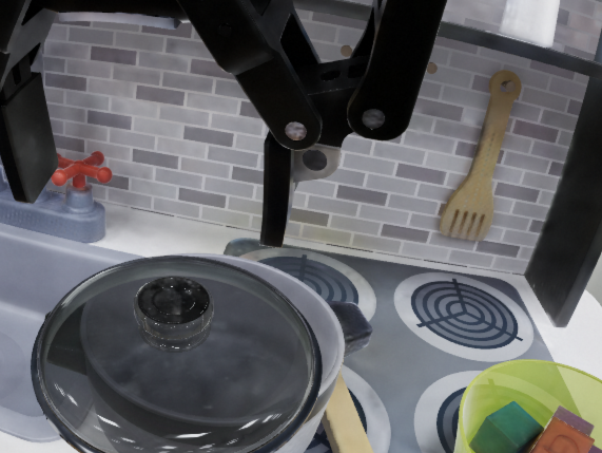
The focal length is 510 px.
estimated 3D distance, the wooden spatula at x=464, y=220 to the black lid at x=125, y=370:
32.6 centimeters
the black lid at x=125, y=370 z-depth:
17.4 centimeters
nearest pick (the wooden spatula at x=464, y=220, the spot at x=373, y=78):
The spot at x=373, y=78
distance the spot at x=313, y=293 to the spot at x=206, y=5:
19.6 centimeters
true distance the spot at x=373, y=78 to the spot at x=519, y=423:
21.6 centimeters
